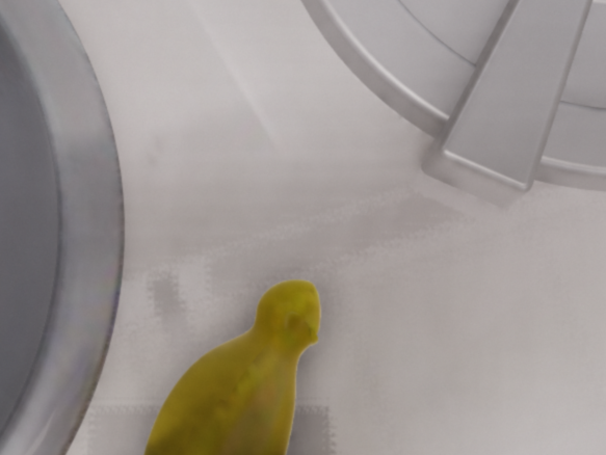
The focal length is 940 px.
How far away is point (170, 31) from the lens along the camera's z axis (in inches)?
6.75

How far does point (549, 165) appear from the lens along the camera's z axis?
0.550ft

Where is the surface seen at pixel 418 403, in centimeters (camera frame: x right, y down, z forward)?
(2.0, 3.0, 16.1)

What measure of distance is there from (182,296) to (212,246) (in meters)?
0.010

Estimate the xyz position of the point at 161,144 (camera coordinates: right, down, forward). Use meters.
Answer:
(-0.025, -0.015, 0.167)

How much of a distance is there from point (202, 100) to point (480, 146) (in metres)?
0.049

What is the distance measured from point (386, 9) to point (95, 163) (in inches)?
2.30

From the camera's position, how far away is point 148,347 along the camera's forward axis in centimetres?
15.9

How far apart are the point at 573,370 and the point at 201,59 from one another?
0.085 m

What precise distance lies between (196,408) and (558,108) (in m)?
0.086

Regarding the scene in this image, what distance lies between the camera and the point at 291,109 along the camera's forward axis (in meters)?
0.170

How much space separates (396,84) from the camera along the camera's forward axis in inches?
6.61

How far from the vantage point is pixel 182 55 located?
6.72 inches

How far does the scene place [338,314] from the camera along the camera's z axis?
16.3 centimetres

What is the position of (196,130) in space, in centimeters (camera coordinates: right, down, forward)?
(-1.9, -1.7, 16.8)

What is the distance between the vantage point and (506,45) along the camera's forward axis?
16.4 cm

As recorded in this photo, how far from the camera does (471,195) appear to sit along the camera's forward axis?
170 mm

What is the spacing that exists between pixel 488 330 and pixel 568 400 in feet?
0.058
